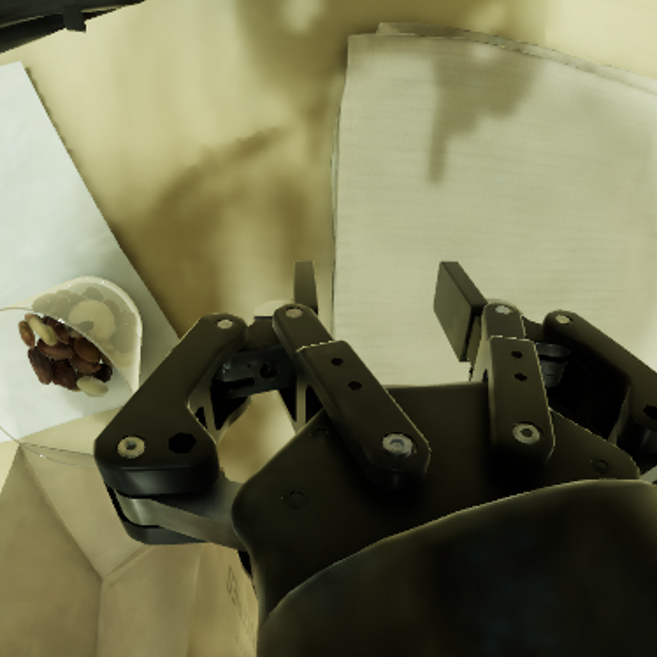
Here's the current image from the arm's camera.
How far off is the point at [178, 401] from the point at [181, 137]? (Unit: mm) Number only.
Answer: 146
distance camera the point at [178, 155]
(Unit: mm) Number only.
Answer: 195
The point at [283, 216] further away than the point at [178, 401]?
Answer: Yes
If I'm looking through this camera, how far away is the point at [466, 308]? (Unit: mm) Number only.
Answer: 143
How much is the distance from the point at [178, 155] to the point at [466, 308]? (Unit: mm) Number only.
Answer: 145
